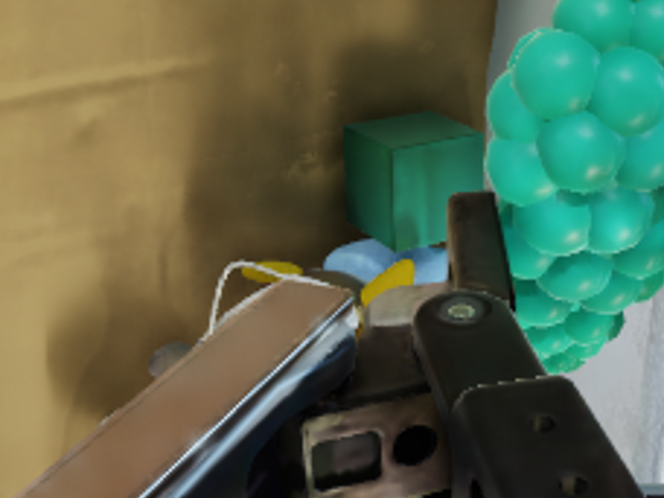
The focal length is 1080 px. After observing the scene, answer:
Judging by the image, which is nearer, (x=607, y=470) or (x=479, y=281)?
(x=607, y=470)

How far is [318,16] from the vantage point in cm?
28.5

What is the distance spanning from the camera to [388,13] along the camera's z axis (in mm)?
296

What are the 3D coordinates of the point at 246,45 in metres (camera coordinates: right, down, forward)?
(-0.022, -0.052, 0.279)

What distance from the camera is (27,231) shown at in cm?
27.5

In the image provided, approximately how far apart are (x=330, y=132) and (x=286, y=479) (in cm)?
19.2

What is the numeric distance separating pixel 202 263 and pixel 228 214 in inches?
0.60

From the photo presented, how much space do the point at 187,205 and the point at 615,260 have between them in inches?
5.89

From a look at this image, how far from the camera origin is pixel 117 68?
0.268m

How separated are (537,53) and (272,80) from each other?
0.149 meters

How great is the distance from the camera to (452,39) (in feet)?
1.013

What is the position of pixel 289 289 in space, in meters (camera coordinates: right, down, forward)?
(-0.005, 0.005, 0.124)

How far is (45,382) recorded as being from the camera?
0.293 meters

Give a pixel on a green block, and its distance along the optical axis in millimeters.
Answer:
(420,167), 288 millimeters

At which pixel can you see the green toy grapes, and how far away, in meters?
(621, 42), 0.145 meters

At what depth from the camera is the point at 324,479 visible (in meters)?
0.122

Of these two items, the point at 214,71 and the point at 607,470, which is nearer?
the point at 607,470

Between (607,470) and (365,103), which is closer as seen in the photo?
(607,470)

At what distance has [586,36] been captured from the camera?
0.145 meters
